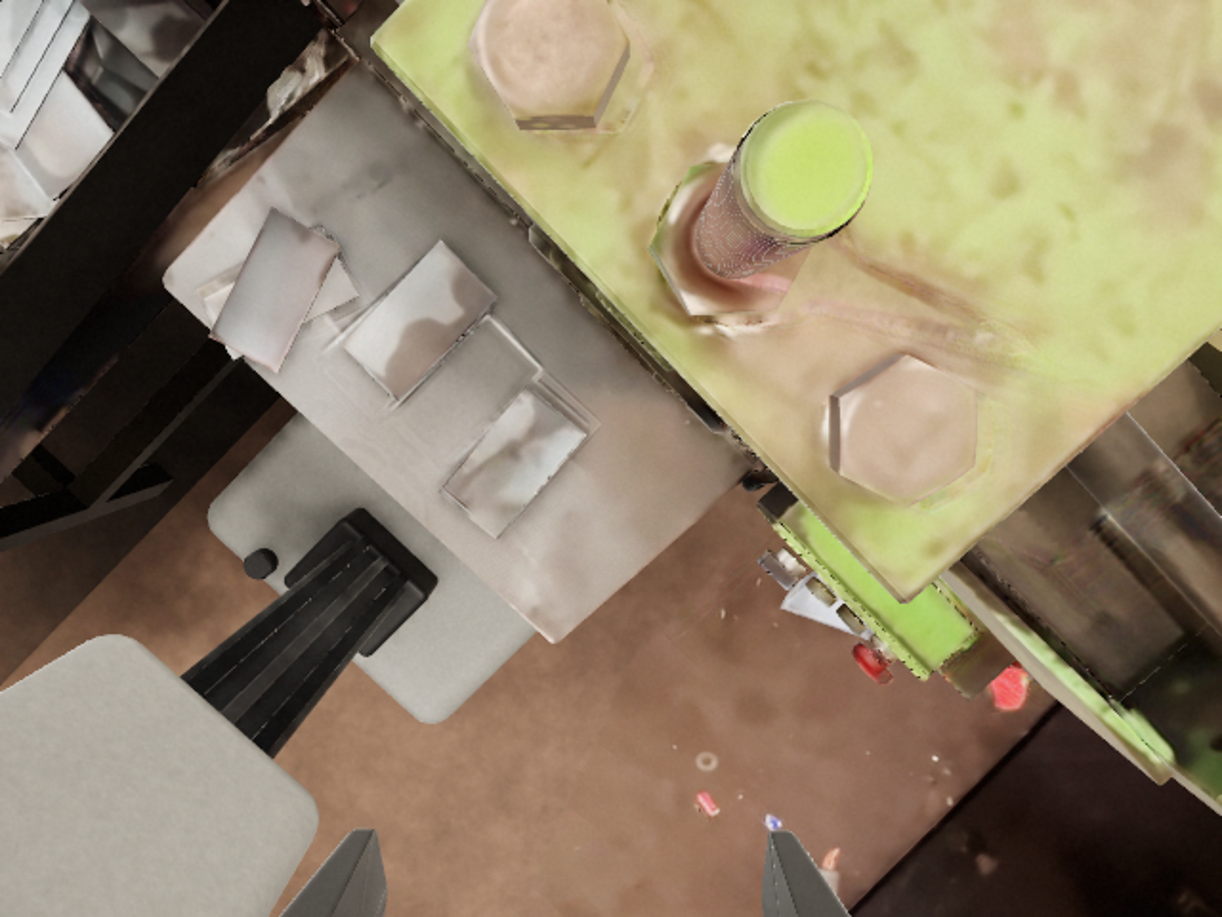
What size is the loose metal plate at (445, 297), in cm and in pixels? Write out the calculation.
Real span ≈ 11.5 cm
Opposite edges: (368, 371), (470, 269)
Apparent span = sqrt((470 - 368)^2 + (371 - 269)^2) = 144 px
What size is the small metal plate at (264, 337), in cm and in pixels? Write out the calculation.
Real span ≈ 11.4 cm
Opposite edges: (242, 354), (306, 225)
Apparent span = sqrt((306 - 242)^2 + (354 - 225)^2) = 144 px
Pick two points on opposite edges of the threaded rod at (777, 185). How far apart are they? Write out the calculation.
Real span ≈ 2.0 cm
Opposite edges: (748, 127), (809, 248)
Apparent span = sqrt((809 - 748)^2 + (248 - 127)^2) = 136 px
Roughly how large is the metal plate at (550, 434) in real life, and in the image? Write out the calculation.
Real span ≈ 11.4 cm
Opposite edges: (467, 515), (556, 409)
Apparent span = sqrt((556 - 467)^2 + (515 - 409)^2) = 138 px
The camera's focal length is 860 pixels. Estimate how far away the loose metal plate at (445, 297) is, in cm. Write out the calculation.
Depth = focal length * real span / apparent span = 860 * 11.5 / 144 = 68.7 cm
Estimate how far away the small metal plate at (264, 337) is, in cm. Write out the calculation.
Depth = focal length * real span / apparent span = 860 * 11.4 / 144 = 68.1 cm
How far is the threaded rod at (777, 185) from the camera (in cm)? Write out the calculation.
Depth = focal length * real span / apparent span = 860 * 2.0 / 136 = 12.6 cm
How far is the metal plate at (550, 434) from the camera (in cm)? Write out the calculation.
Depth = focal length * real span / apparent span = 860 * 11.4 / 138 = 71.0 cm
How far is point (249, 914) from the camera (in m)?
0.402
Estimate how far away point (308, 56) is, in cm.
68.6
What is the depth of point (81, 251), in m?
0.644
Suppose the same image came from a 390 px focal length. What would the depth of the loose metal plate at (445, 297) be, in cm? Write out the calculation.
Depth = focal length * real span / apparent span = 390 * 11.5 / 144 = 31.1 cm
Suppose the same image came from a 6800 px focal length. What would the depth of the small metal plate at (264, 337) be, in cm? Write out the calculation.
Depth = focal length * real span / apparent span = 6800 * 11.4 / 144 = 538.3 cm
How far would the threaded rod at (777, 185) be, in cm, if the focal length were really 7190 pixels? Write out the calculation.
Depth = focal length * real span / apparent span = 7190 * 2.0 / 136 = 105.7 cm
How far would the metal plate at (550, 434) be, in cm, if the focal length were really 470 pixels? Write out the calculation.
Depth = focal length * real span / apparent span = 470 * 11.4 / 138 = 38.8 cm
